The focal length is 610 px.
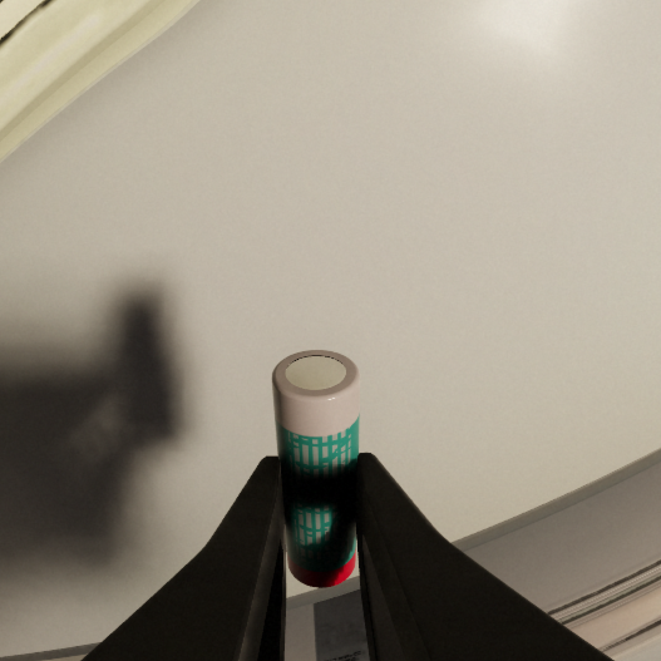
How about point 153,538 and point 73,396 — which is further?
point 153,538

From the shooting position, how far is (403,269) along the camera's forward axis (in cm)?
17.0

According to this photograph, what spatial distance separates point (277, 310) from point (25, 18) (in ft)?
0.345

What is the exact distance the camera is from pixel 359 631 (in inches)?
17.57

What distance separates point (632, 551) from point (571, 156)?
1.137 feet

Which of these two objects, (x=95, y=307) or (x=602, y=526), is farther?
(x=602, y=526)

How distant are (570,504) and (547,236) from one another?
117mm

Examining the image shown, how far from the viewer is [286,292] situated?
0.173 meters

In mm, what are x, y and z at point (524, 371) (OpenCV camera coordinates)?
(63, 14, 190)

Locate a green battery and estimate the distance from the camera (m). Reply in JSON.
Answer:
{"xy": [322, 542], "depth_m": 0.107}

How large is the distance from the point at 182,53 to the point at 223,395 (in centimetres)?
10.4

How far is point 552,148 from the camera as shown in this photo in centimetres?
15.4

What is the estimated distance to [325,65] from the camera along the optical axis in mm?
141

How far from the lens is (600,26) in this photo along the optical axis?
0.136m

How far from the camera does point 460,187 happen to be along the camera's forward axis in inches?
6.25

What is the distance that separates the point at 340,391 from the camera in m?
0.091

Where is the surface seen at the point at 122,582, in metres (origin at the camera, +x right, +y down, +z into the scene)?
(-0.090, 0.111, 0.240)

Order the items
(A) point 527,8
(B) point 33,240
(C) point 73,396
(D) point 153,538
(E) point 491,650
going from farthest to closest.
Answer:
(D) point 153,538, (C) point 73,396, (B) point 33,240, (A) point 527,8, (E) point 491,650
